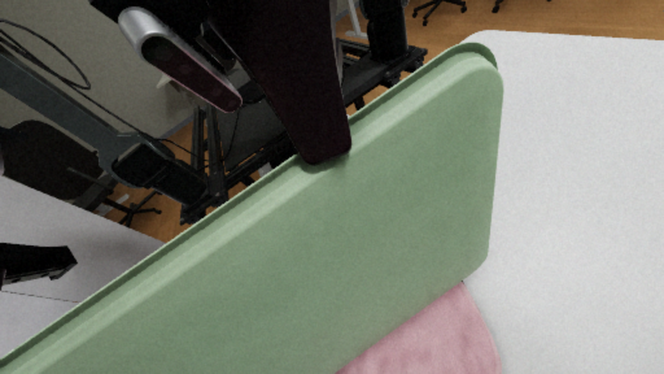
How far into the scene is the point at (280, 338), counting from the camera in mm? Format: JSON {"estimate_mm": 157}
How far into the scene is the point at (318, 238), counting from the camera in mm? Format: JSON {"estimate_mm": 116}
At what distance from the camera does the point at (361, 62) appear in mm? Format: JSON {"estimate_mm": 587}
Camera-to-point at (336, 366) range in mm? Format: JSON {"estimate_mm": 239}
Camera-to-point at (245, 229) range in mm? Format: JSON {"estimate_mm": 95}
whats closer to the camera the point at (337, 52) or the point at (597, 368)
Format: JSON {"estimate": "point at (337, 52)"}
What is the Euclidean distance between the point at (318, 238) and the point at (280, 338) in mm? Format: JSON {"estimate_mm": 98}
